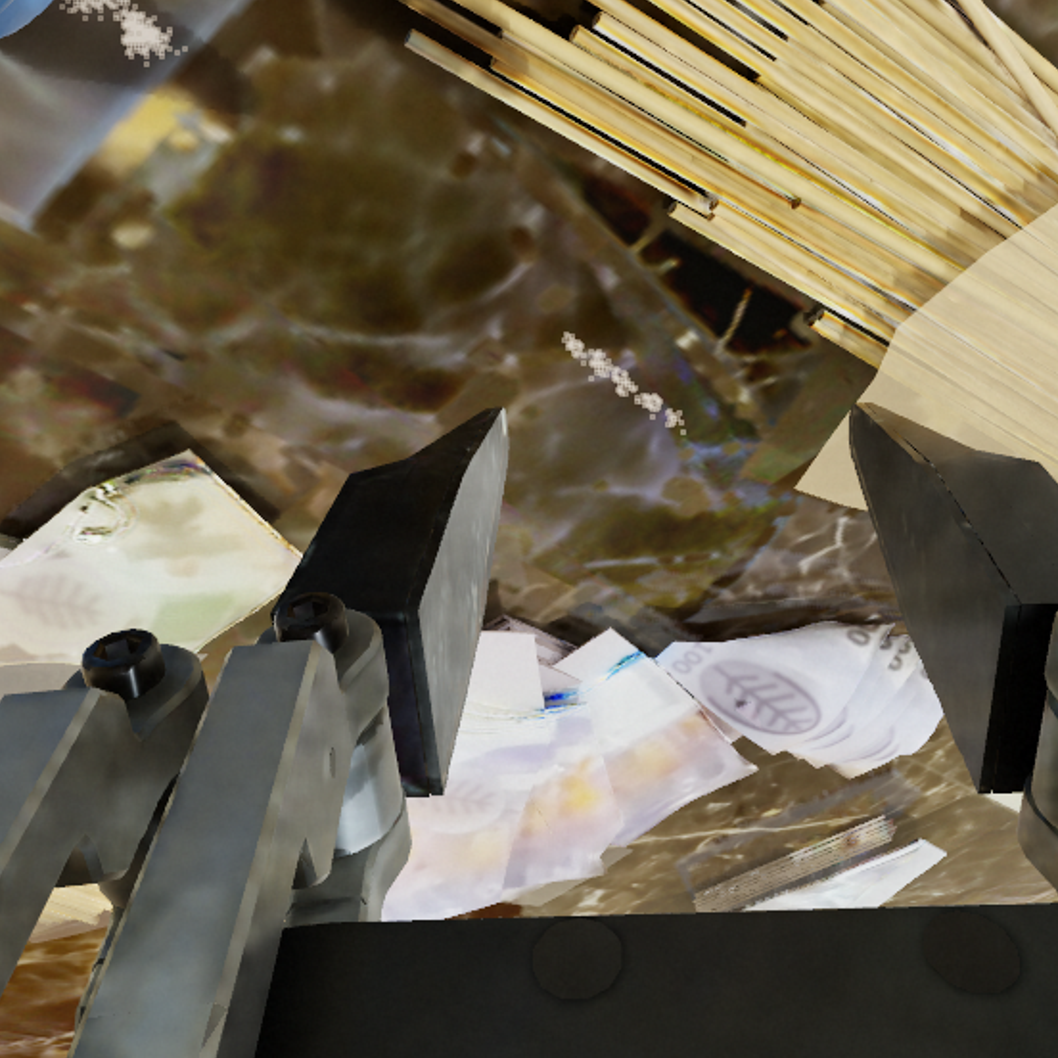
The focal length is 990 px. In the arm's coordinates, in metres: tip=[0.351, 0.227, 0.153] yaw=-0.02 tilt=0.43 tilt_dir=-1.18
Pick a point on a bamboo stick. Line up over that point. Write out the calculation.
Bamboo stick: at (991, 29)
Spot straight below the gripper: (588, 141)
Offset right in the picture ≈ 0.079 m
Offset up in the picture ≈ 0.015 m
Picture right, in the arm's axes = (cos(yaw), sin(yaw)) = (cos(-0.02), sin(-0.02)) = (1.000, -0.020)
Picture up, in the arm's axes = (-sin(yaw), cos(yaw)) = (0.020, 1.000)
Move = offset right × picture right + offset up × picture up = 0.079 × (1.000, -0.020) + 0.015 × (0.020, 1.000) = (0.079, 0.013) m
Target = tip + move = (0.351, 0.227) + (0.079, 0.013) = (0.430, 0.240) m
Length of the move = √(0.079² + 0.013²) = 0.080 m
Lined up before moving (within 0.02 m)? 0.080 ≥ 0.02, so no
